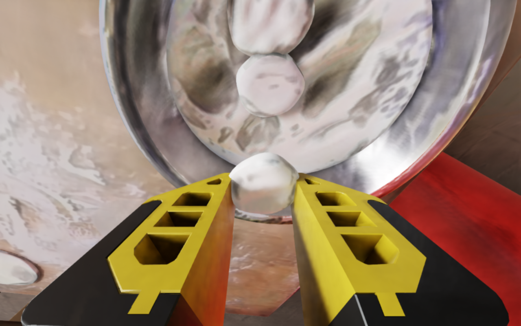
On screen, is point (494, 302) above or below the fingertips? below
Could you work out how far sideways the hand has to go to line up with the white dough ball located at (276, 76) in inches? right by 0.2
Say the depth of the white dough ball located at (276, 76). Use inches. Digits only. 3.5
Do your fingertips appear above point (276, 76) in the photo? no
